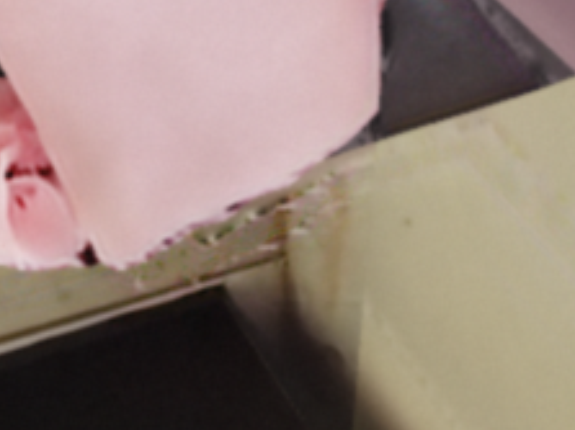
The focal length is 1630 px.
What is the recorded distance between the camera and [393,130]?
33.5cm

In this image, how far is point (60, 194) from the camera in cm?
25.5

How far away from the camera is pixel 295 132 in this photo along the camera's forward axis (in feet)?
0.791

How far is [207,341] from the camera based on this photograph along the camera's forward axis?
4.576 ft

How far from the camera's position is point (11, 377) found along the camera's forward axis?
4.450ft

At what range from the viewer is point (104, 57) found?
0.238 meters

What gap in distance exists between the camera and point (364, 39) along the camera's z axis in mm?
237
